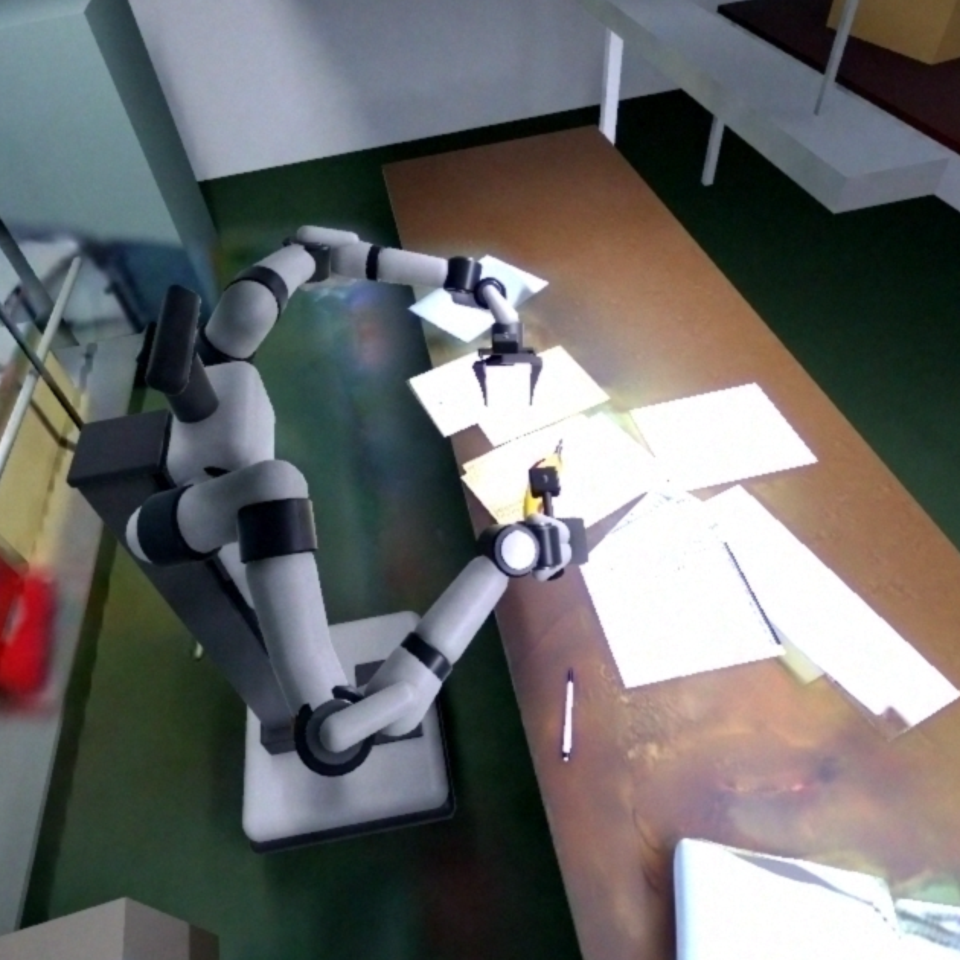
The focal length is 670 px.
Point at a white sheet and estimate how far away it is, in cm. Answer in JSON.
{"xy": [738, 435], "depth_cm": 130.0}
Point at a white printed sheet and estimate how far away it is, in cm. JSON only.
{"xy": [642, 604], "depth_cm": 108.3}
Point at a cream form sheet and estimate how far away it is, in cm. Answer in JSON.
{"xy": [524, 421], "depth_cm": 139.2}
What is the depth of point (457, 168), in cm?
220.8
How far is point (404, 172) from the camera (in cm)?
223.2
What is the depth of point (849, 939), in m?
0.73
